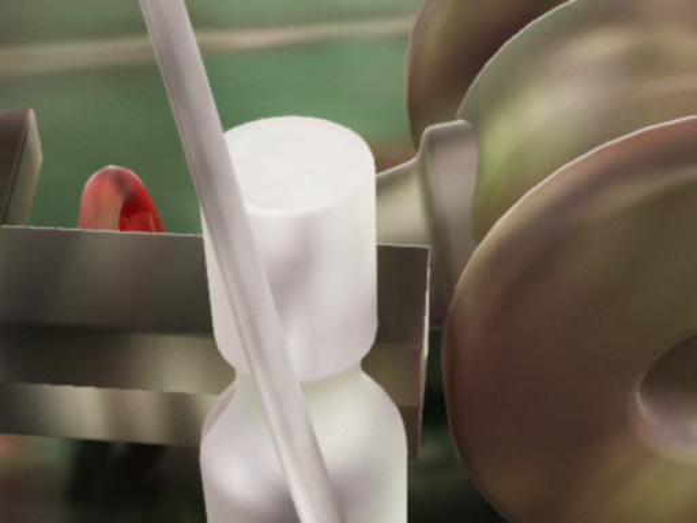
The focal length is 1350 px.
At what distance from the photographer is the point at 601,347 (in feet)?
1.214

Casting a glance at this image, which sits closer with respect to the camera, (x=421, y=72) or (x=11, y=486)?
(x=11, y=486)

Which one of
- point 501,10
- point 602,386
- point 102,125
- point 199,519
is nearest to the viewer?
point 602,386

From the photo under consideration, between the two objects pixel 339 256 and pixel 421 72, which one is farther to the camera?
pixel 421 72

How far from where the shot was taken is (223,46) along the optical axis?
0.721 metres

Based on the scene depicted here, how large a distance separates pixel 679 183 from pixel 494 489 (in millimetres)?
115

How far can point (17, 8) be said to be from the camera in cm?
76.2

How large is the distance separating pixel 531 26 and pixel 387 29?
0.959 feet

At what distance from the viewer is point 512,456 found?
0.395m

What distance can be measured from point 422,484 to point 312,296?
19.3 cm

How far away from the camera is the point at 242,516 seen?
1.067ft

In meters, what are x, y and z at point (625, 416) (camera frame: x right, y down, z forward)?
(0.079, 0.044, 0.386)

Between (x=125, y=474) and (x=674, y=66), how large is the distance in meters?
0.231

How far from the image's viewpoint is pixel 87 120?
2.178 ft

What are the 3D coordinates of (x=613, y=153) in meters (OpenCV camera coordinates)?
(0.069, -0.028, 0.355)

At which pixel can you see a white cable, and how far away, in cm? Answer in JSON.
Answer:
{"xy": [308, 467], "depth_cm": 24.7}

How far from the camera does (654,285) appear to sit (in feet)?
1.173

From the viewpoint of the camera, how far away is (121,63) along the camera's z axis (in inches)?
27.91
